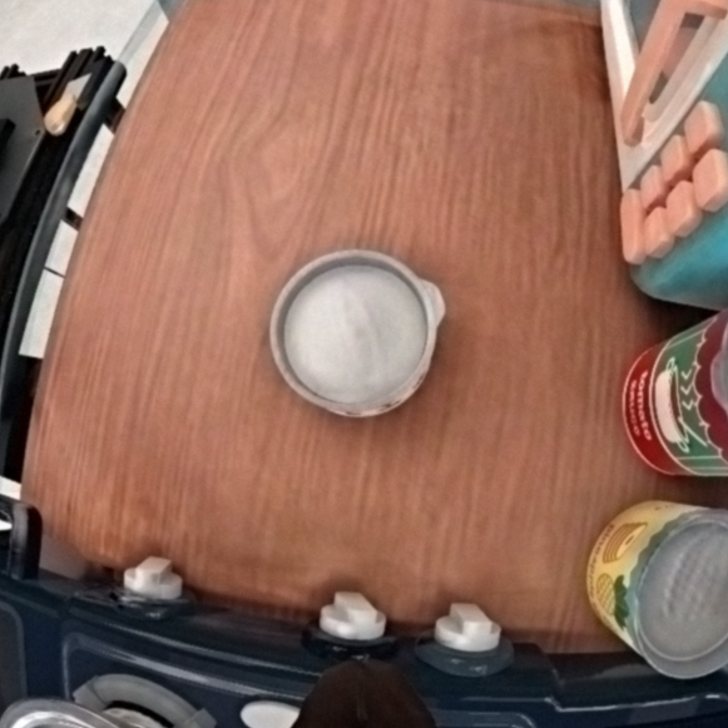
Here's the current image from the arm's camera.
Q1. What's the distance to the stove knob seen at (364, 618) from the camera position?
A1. 7.1 inches.

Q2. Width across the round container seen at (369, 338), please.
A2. 2.6 inches.

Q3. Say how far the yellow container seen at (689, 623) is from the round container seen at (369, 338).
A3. 6.9 inches.

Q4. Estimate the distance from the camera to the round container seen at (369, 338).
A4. 8.0 inches.

